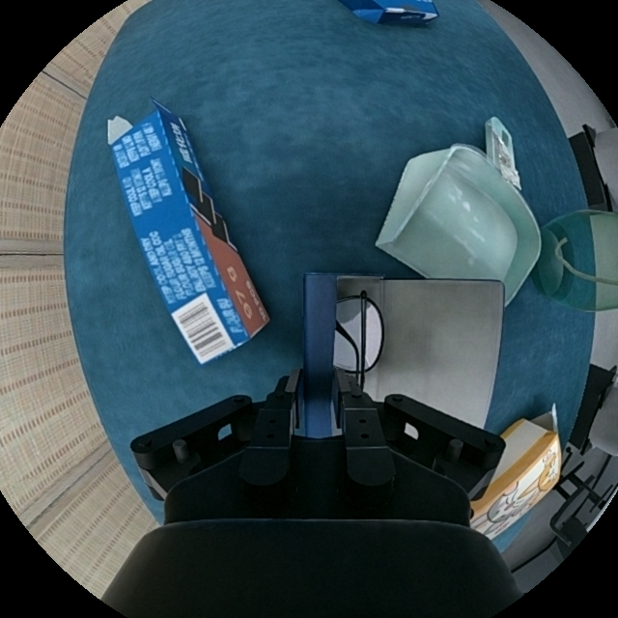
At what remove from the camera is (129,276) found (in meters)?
0.196

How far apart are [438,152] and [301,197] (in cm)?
12.5

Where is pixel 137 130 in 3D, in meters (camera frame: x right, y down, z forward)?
(-0.140, -0.145, 0.129)

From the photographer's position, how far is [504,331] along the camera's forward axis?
0.646ft

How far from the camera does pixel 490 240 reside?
184 mm

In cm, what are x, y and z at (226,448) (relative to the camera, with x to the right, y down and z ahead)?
(-3.7, 6.2, 9.3)

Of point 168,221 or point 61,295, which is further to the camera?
point 61,295

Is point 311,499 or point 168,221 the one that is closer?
point 311,499

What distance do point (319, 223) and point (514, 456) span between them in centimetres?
31.8

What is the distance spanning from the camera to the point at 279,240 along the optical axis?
0.191m

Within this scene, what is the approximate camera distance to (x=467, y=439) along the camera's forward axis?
0.208 ft

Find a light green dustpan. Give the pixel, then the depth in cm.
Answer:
[428,230], 18.5 cm

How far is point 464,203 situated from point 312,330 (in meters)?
0.183

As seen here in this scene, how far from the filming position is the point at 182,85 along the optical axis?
0.549 ft

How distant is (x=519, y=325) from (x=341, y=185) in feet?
0.762

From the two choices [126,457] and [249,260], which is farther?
[126,457]

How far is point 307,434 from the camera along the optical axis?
0.483 feet

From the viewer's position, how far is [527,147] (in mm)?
168
